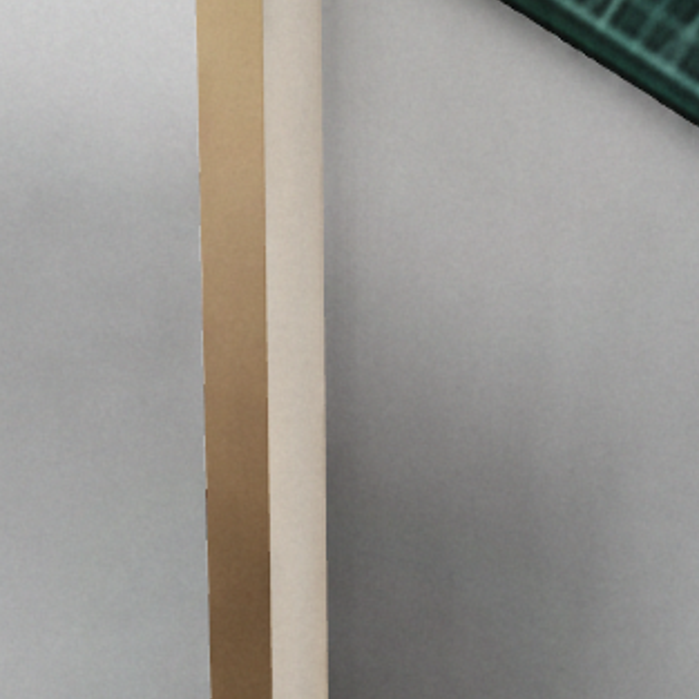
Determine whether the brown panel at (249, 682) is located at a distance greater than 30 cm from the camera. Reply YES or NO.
NO
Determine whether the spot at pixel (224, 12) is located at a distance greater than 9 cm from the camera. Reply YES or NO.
YES
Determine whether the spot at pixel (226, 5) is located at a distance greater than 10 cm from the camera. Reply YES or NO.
YES
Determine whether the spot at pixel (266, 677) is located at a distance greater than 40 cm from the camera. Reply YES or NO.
NO
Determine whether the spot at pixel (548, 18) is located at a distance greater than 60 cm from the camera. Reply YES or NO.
NO
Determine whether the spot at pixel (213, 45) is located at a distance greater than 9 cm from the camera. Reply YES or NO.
YES
